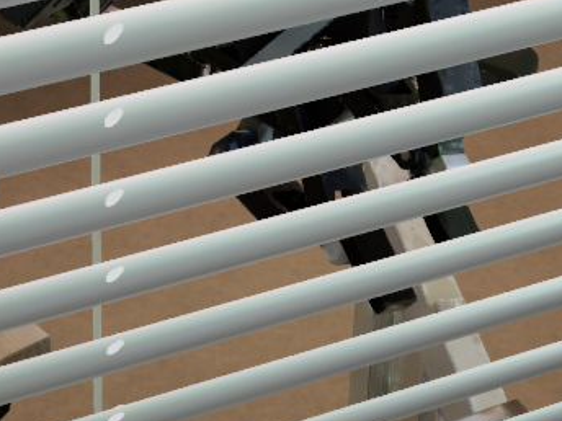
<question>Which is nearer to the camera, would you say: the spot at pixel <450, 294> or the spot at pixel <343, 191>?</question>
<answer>The spot at pixel <343, 191></answer>
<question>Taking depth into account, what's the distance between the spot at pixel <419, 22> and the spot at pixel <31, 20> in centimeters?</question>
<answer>About 15 cm</answer>
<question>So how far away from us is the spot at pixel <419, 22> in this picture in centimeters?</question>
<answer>About 98 cm</answer>
